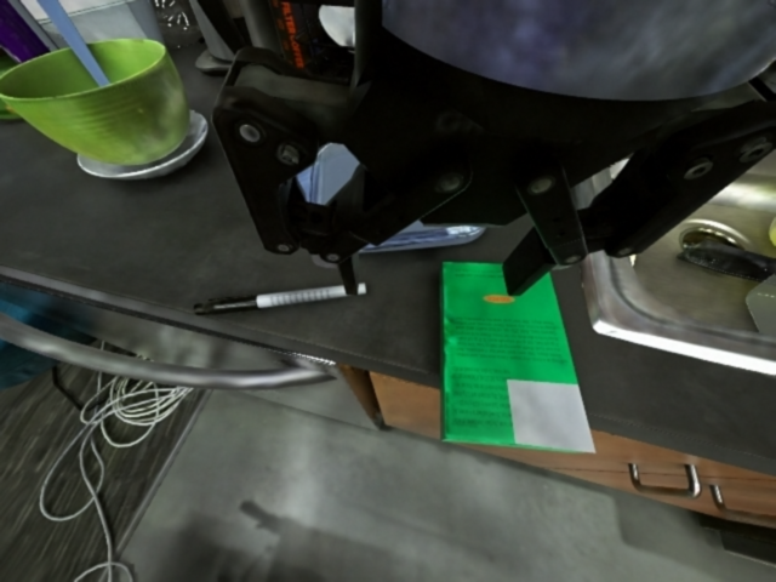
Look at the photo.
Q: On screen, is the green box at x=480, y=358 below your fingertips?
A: Yes
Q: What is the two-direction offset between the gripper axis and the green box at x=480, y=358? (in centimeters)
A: Right 3.6 centimeters, then down 3.7 centimeters
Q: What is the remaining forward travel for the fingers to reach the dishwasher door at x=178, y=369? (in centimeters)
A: 14.3 centimeters
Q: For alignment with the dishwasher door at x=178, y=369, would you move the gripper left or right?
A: Left
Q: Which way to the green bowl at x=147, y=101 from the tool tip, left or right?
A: Left
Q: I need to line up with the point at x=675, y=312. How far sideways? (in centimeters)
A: Right 20.2 centimeters
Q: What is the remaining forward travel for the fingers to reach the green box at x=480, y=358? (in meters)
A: 0.025 meters
